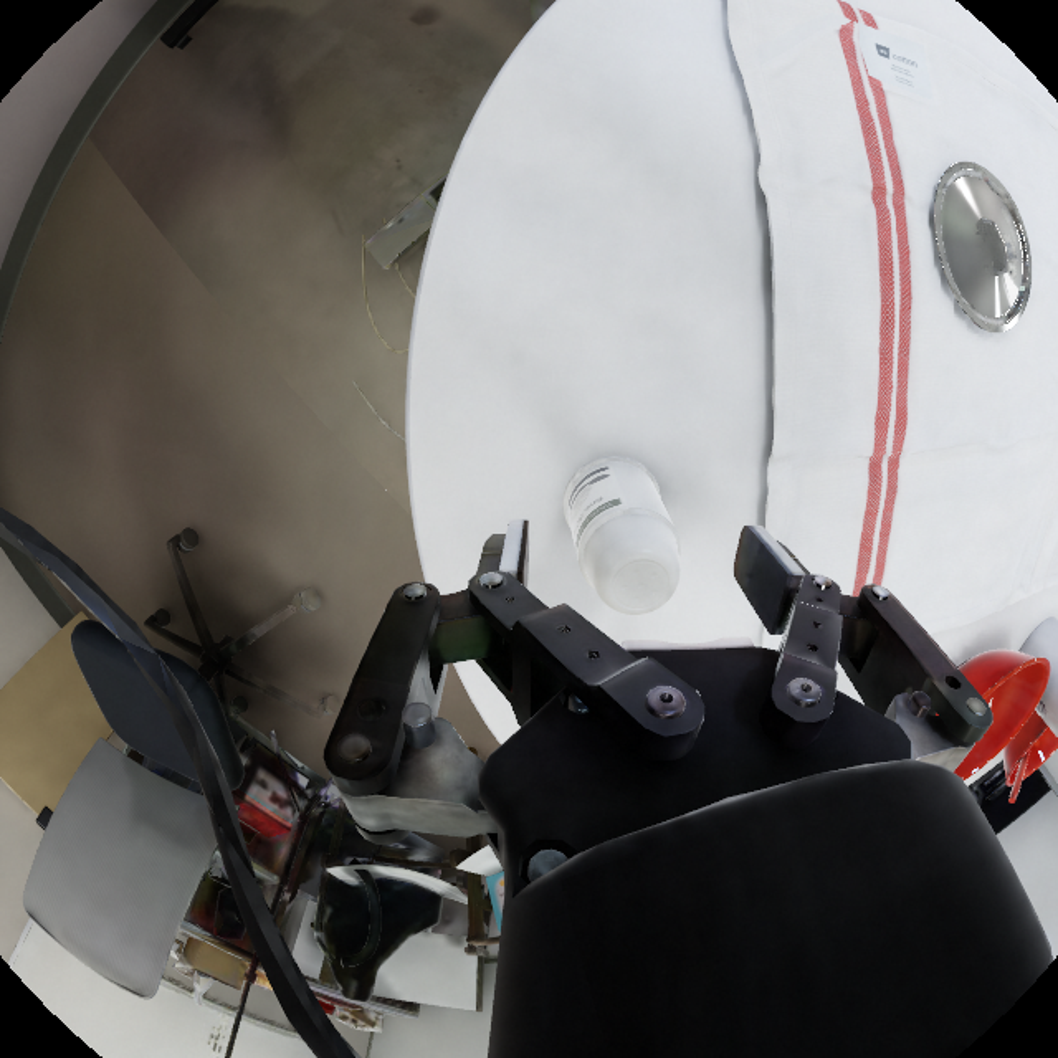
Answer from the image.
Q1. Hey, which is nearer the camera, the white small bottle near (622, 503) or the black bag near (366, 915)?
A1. the white small bottle

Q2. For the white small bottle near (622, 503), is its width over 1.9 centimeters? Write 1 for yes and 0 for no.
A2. 1

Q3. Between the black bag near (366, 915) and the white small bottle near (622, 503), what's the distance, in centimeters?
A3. 154 centimeters

